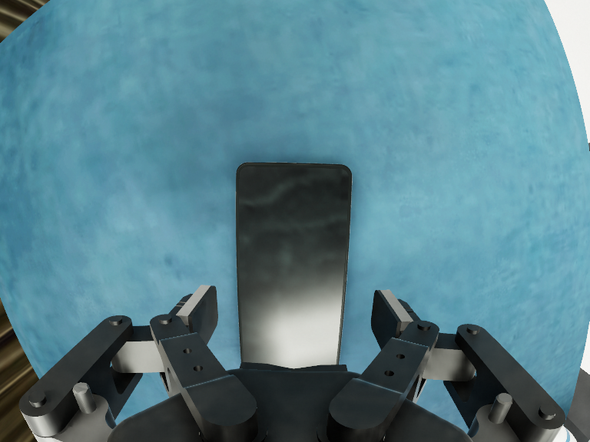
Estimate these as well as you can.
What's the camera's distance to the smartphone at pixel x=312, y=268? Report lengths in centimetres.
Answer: 19.2 cm.
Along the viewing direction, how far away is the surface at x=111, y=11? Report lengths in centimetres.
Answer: 17.2 cm.
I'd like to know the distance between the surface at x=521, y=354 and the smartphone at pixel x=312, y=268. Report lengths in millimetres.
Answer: 224 mm.
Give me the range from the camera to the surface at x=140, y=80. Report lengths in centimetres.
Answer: 18.2 cm.
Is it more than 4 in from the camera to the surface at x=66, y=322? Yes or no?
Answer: Yes.
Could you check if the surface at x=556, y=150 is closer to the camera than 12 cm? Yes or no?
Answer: No.
